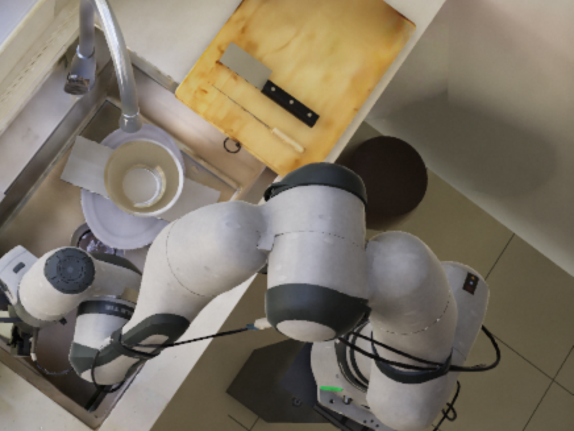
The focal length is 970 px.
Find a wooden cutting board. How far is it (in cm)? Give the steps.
Position in the image: (299, 28)
Opposite edges: (227, 18), (356, 113)
Size in the image = sqrt((356 - 227)**2 + (113 - 18)**2) = 160 px
True size ~ 29.7 cm
Distance = focal length * true size / size in the image = 970 * 29.7 / 160 = 180.1 cm
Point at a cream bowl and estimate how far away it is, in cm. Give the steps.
Position in the image: (145, 173)
Opposite edges: (143, 138), (143, 217)
Size in the image = 217 - 138 = 79 px
True size ~ 15.4 cm
Distance = focal length * true size / size in the image = 970 * 15.4 / 79 = 189.1 cm
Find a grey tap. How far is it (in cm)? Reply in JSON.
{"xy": [87, 73], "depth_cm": 168.3}
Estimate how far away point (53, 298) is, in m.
1.356
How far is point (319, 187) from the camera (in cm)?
113.3
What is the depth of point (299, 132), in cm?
177.6
